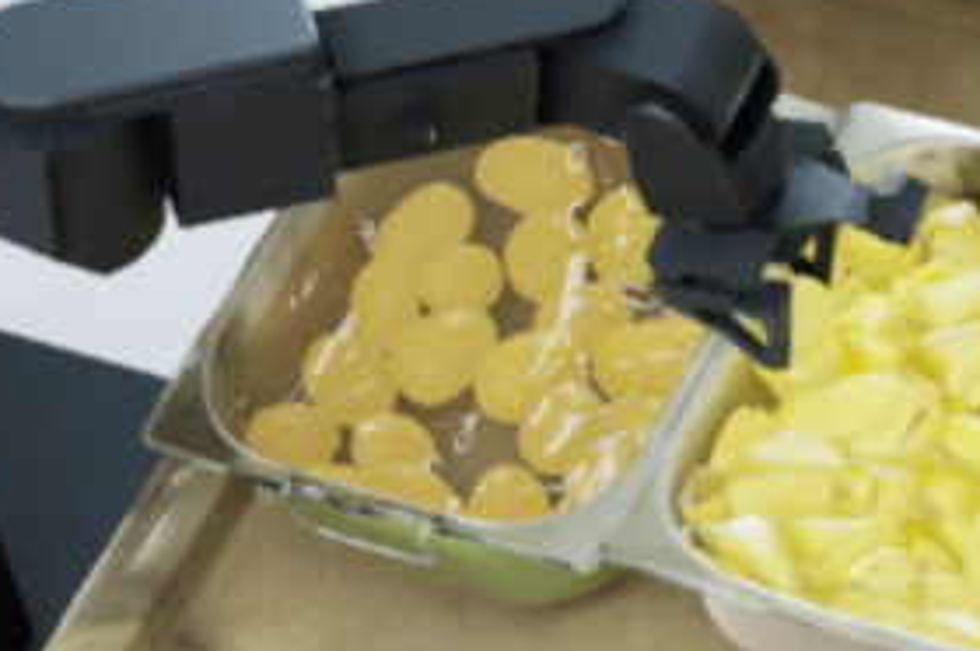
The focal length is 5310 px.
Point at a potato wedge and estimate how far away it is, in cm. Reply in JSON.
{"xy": [827, 404], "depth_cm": 273.4}
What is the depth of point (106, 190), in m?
2.496
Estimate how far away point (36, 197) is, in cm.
248.2
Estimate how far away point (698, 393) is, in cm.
273.2
